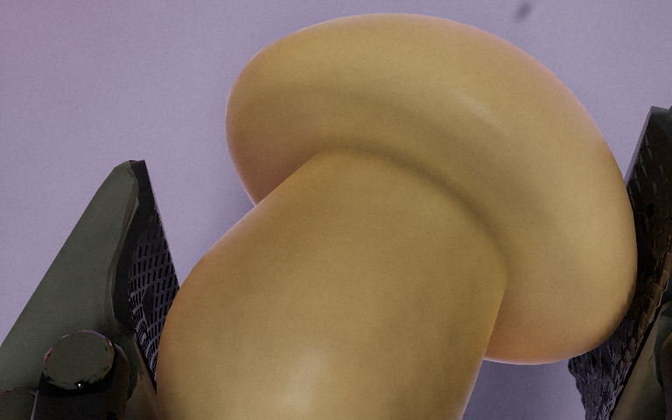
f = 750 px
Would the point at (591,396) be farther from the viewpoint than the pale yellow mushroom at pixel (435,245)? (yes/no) Yes.
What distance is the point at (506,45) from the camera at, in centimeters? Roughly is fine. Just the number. 10
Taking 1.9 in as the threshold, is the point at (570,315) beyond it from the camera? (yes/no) Yes.
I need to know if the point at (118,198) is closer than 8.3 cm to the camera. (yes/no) No.
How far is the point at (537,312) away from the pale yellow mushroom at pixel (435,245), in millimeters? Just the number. 25
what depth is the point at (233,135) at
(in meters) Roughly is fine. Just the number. 0.12
